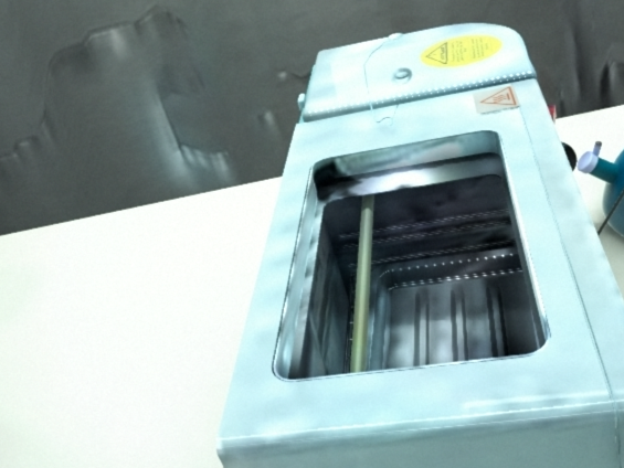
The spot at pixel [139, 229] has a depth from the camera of 36.5 inches.
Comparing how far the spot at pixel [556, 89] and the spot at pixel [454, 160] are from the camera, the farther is the spot at pixel [556, 89].
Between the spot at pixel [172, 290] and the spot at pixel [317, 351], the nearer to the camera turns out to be the spot at pixel [317, 351].
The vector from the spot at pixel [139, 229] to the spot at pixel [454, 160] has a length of 21.3 inches.
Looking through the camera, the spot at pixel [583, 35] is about 51.5 inches away.
